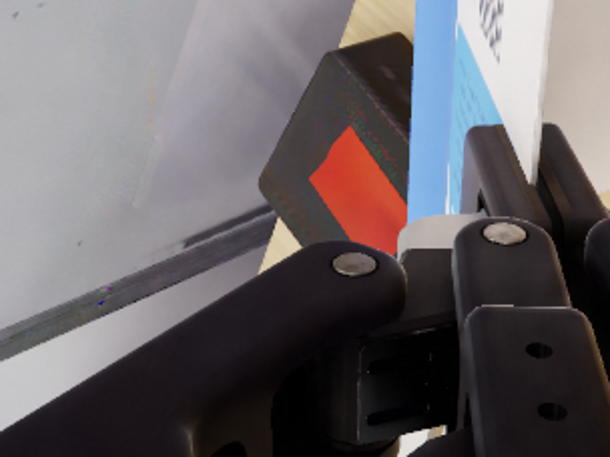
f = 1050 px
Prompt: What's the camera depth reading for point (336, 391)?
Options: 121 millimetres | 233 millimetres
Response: 121 millimetres

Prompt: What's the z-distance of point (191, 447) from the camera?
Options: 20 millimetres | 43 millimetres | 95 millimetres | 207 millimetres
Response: 95 millimetres

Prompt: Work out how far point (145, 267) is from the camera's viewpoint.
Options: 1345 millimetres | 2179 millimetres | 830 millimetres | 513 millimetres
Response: 1345 millimetres

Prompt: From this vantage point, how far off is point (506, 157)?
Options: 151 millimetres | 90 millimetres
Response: 151 millimetres

